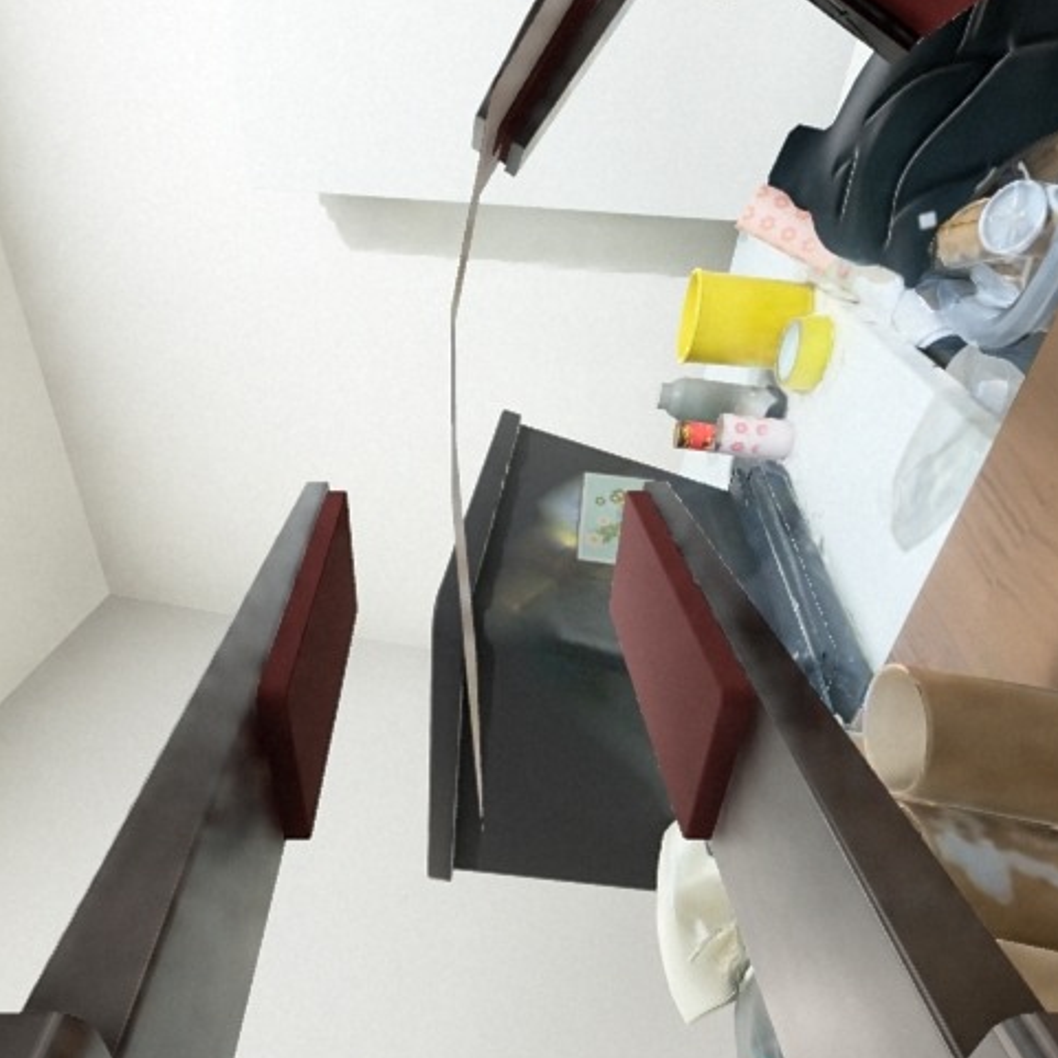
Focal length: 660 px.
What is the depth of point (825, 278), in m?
0.96
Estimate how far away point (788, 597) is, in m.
0.72
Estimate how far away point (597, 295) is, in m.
1.75
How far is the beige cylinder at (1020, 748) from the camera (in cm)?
29.8
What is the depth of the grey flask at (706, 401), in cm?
96.5
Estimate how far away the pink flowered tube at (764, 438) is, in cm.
93.6
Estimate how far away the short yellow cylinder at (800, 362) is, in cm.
85.2
